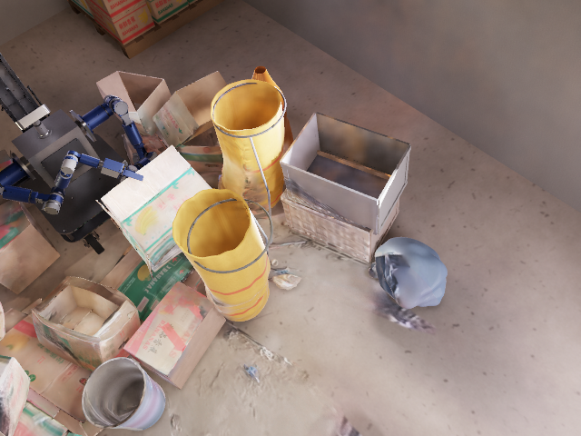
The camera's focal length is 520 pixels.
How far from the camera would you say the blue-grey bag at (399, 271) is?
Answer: 2.58m
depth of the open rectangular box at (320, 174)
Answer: 2.81m
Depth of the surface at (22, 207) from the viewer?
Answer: 2.94m
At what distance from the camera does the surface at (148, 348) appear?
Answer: 2.40m
